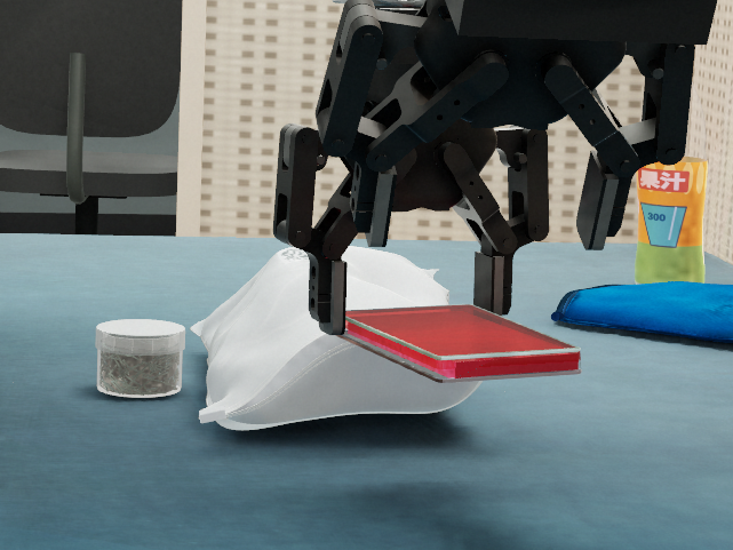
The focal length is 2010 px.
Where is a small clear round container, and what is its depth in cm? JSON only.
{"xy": [166, 382], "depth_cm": 121.0}
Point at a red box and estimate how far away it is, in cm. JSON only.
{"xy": [477, 373], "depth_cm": 92.1}
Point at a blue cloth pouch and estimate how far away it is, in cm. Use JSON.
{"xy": [720, 323], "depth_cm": 146.9}
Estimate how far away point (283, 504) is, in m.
0.990
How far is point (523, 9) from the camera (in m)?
0.687
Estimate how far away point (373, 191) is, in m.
0.804
